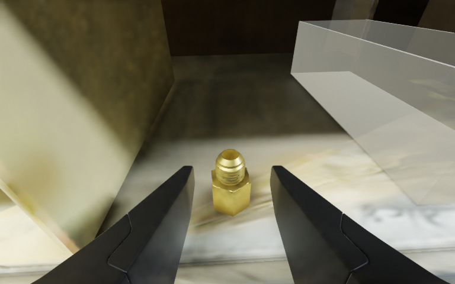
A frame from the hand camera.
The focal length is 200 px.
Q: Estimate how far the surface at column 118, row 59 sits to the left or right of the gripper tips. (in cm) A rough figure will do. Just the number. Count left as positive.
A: +7
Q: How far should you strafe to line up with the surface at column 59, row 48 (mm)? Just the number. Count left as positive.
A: +66
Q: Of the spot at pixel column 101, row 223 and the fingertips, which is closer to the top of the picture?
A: the fingertips
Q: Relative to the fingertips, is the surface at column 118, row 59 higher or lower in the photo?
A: higher
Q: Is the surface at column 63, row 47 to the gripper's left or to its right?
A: left
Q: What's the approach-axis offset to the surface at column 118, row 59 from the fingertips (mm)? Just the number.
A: 57
